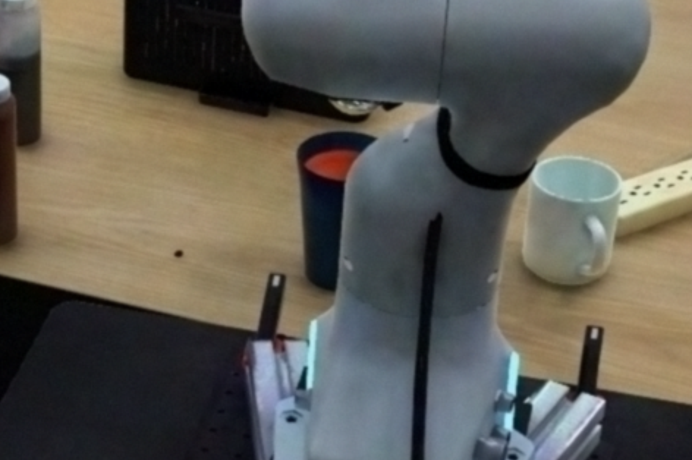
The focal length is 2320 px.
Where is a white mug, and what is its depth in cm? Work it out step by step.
Pixel: (581, 224)
Edges: (559, 282), (580, 156)
Span in pixels = sqrt((580 - 559)^2 + (282 - 156)^2) = 128 px
Actual span: about 11.3 cm
Depth = focal length * actual span / span in pixels = 2320 * 11.3 / 128 = 204.8 cm
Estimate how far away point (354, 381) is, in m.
1.549
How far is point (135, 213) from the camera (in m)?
2.099
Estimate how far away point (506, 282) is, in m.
2.025
